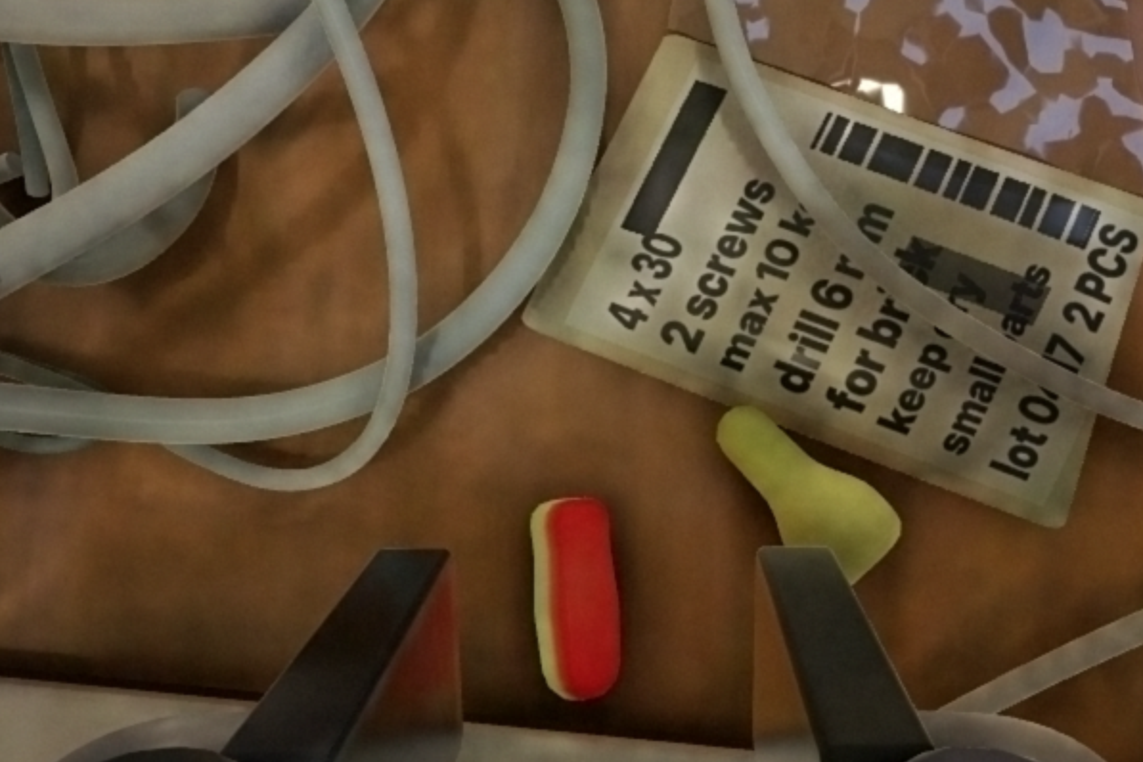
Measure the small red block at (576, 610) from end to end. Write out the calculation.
Actual span ≈ 2.6 cm
Opposite edges: (568, 498), (583, 700)
Span in pixels = √((583 − 568)² + (700 − 498)²) = 203 px
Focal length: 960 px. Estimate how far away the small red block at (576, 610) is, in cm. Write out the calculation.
Depth = focal length × actual span ÷ span in pixels = 960 × 2.6 ÷ 203 = 12.3 cm
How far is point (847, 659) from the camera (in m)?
0.069
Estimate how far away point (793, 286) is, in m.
0.133
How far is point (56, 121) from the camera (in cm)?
11.2
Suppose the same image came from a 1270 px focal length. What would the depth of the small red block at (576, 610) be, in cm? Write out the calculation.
Depth = focal length × actual span ÷ span in pixels = 1270 × 2.6 ÷ 203 = 16.3 cm
